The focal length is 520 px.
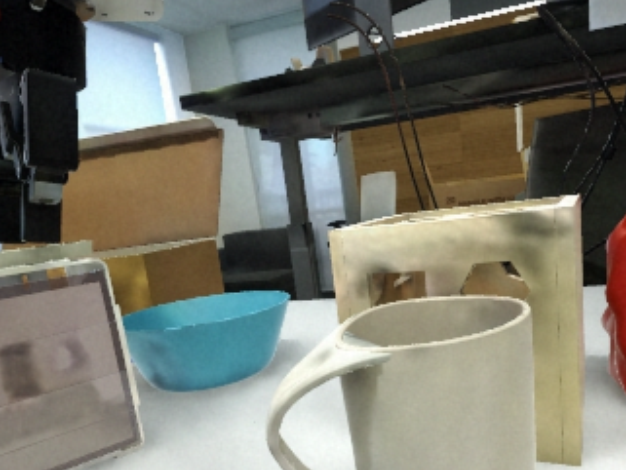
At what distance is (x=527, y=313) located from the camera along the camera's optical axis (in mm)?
205

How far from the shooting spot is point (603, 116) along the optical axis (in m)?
1.542

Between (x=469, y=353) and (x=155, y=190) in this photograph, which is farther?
(x=155, y=190)

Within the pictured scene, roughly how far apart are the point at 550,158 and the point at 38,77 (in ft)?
5.026

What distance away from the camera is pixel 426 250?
0.293 meters

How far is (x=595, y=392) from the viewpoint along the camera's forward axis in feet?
1.146

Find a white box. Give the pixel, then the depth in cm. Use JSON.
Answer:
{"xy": [43, 385], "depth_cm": 33.6}

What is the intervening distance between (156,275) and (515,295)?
1.483ft

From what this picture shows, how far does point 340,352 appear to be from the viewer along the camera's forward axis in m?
0.207

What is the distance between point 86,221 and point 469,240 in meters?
0.796

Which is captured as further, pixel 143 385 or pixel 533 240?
pixel 143 385

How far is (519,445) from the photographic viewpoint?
0.645 feet

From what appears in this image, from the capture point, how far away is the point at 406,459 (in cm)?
19.2

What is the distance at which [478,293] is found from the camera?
16.16 inches

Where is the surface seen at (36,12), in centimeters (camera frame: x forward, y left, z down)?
(37.9, 17.6, -14.1)

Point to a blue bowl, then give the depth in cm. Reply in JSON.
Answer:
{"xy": [178, 332], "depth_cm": 45.7}

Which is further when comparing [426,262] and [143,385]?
[143,385]

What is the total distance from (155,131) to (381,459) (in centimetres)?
82.3

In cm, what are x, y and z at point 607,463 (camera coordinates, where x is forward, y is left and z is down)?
(25.8, -16.2, 12.5)
